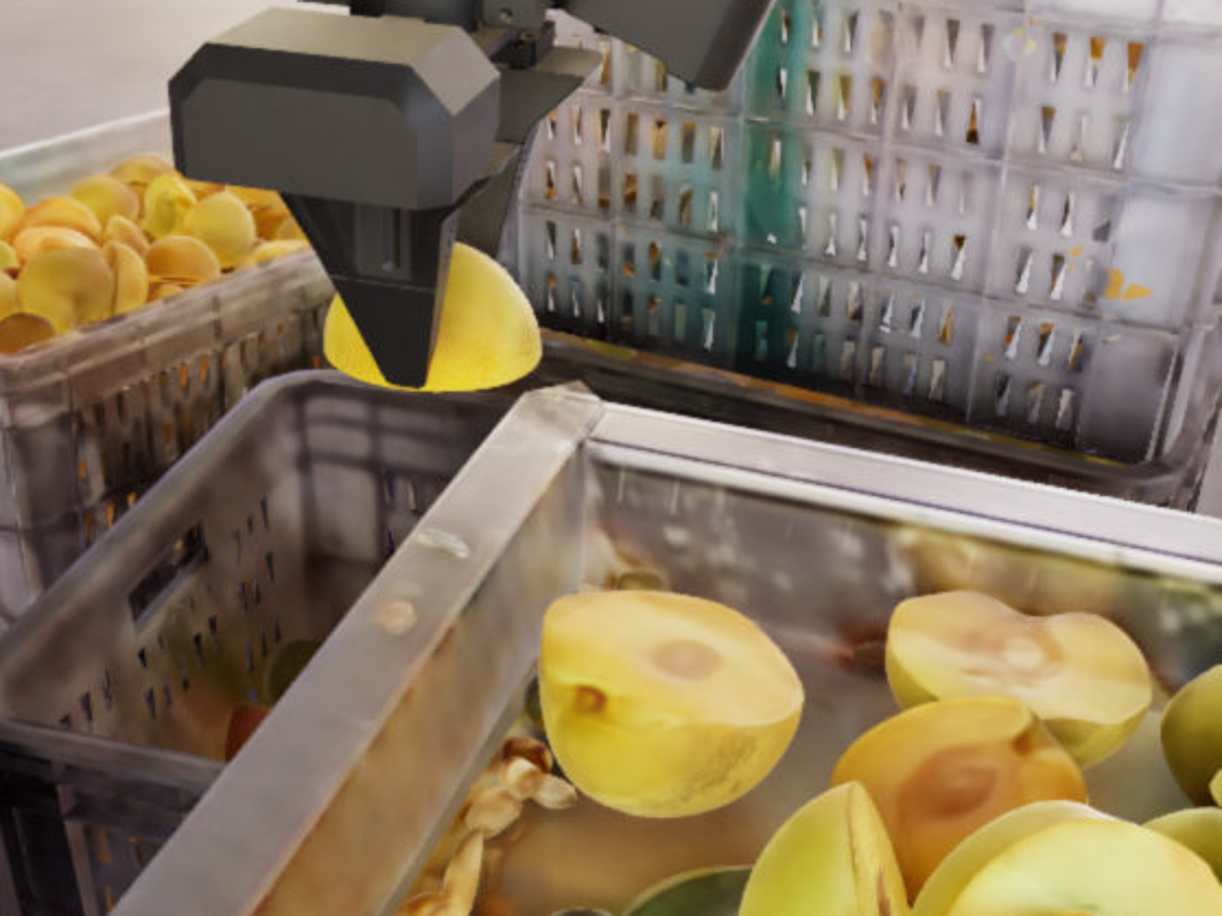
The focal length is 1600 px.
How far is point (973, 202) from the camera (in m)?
0.828
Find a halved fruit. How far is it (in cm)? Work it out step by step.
Position in the image: (674, 680)
Opposite edges: (539, 703), (801, 703)
Size in pixels = 801 - 539 = 262 px
Real size ~ 6.4 cm
Distance = focal length * real size / size in pixels = 1600 * 6.4 / 262 = 39.1 cm
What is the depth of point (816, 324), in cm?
90.6
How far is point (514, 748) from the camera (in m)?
0.418
